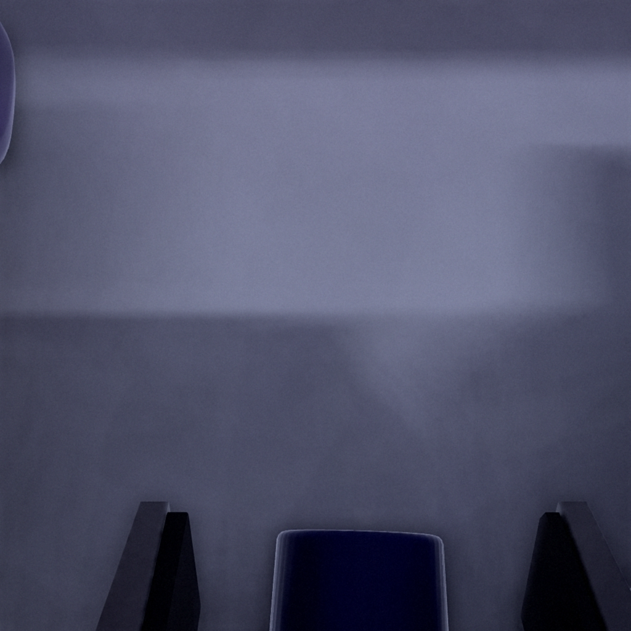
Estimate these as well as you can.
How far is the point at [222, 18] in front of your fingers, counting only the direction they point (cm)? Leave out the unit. 11.8
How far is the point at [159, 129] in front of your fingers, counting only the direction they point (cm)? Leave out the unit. 9.3
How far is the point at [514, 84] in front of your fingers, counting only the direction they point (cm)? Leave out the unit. 10.3
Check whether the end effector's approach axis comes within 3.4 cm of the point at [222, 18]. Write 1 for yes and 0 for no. 0
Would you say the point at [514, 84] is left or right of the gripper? right
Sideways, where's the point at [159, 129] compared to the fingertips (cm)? 4.3 to the left
